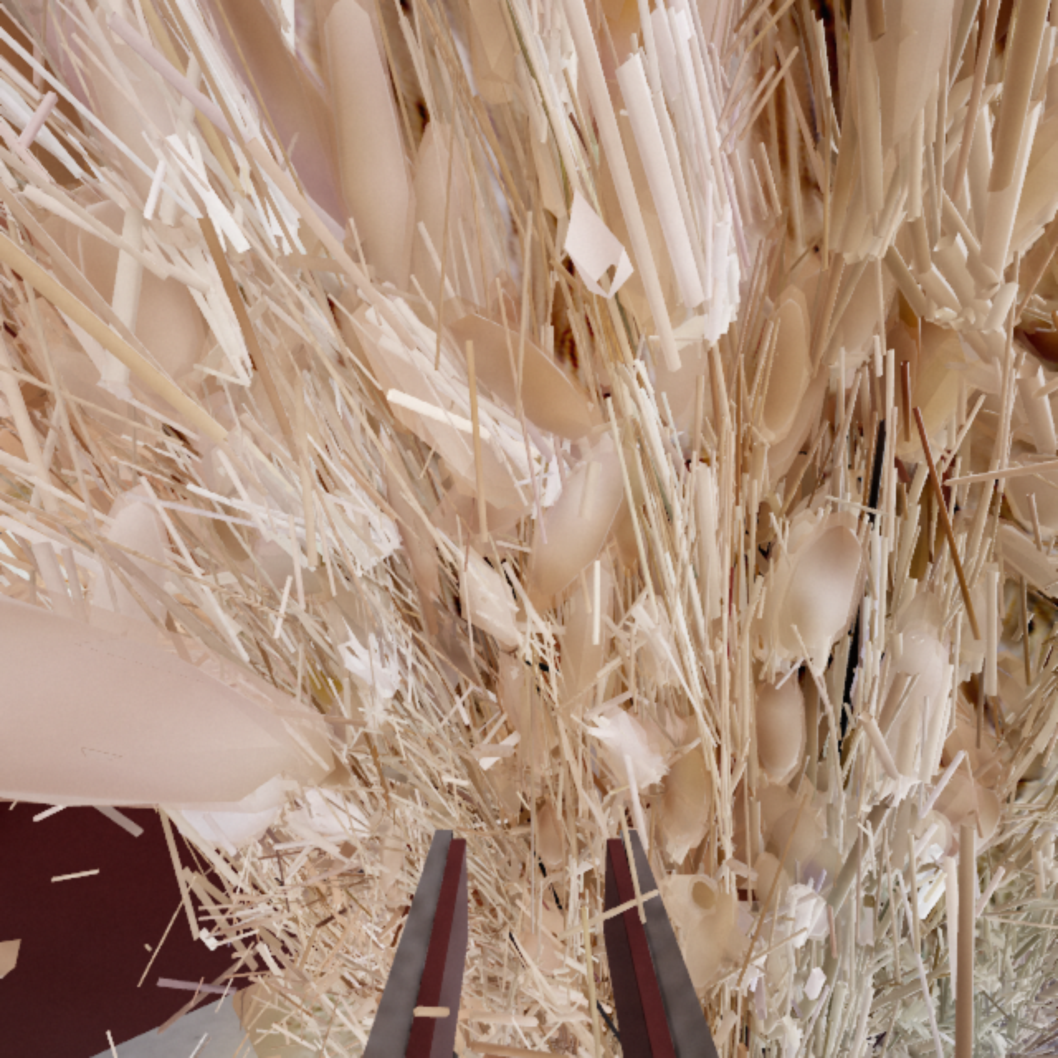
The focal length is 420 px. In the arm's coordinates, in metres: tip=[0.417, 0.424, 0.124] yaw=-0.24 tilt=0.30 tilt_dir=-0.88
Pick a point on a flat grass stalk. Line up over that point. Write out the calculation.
Flat grass stalk: pixel (526, 716)
Where the gripper would land: (492, 705)
Offset right in the picture ≈ 0.006 m
Offset up in the picture ≈ 0.015 m (measured in the arm's xy plane; from this camera angle, the point appears below the landing spot)
Picture right, in the arm's axes = (cos(yaw), sin(yaw)) = (cos(-0.24), sin(-0.24)) = (0.971, -0.238)
Picture up, in the arm's axes = (-sin(yaw), cos(yaw)) = (0.238, 0.971)
Move = offset right × picture right + offset up × picture up = 0.006 × (0.971, -0.238) + 0.015 × (0.238, 0.971) = (0.009, 0.013) m
Goal = tip + move = (0.417, 0.424) + (0.009, 0.013) = (0.426, 0.437) m
Distance to move = √(0.009² + 0.013²) = 0.016 m
Lined up before the move (within 0.02 m)? 0.016 < 0.02, so yes
